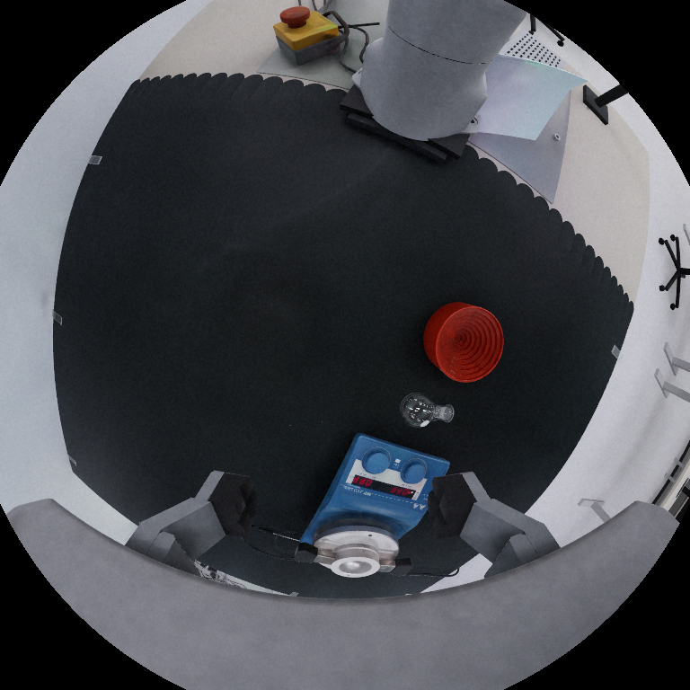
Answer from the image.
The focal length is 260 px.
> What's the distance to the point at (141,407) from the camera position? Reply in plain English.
That's 37.7 cm.
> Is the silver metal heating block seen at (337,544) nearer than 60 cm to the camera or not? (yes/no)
Yes
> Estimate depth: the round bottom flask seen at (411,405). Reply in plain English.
Depth: 31.8 cm.
